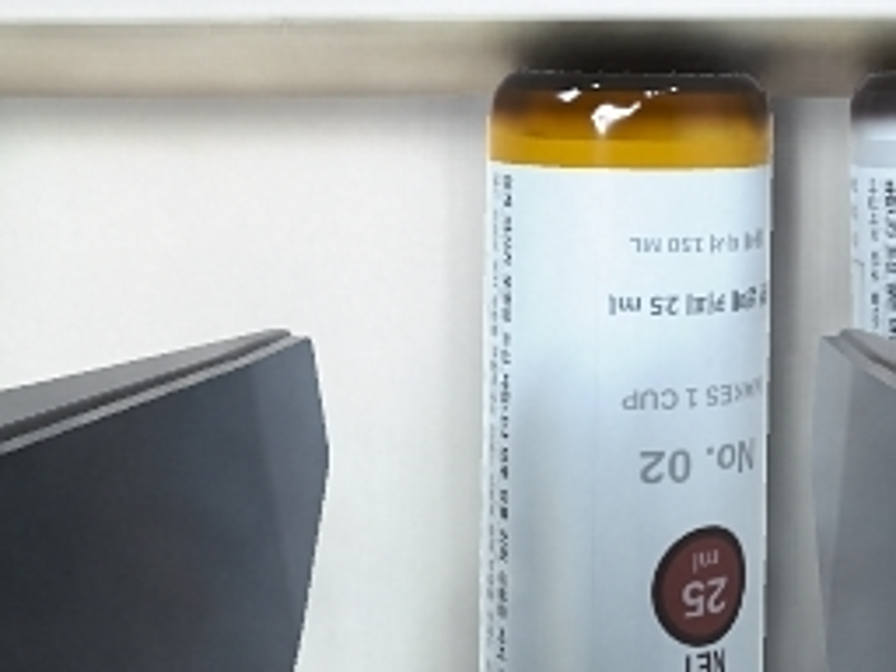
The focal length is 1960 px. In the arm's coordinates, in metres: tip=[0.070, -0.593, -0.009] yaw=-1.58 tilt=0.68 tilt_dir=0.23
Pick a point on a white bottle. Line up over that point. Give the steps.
White bottle: at (593, 572)
Spot straight below the gripper: (663, 317)
Error right in the image ≈ -0.005 m
Error up in the image ≈ -0.020 m
Image right, in the arm's axes = (cos(yaw), sin(yaw)) = (cos(-1.58), sin(-1.58)) = (-0.009, -1.000)
Image up, in the arm's axes = (-sin(yaw), cos(yaw)) = (1.000, -0.009)
Move = error right * image right + error up * image up = -0.005 * (-0.009, -1.000) + (-0.020) * (1.000, -0.009) = (-0.020, 0.005) m
Target = tip + move = (0.070, -0.593) + (-0.020, 0.005) = (0.050, -0.588) m
Distance to move = sqrt((-0.020)^2 + 0.005^2) = 0.021 m
Lined up to begin with (within 0.02 m)? 0.021 >= 0.02, so no
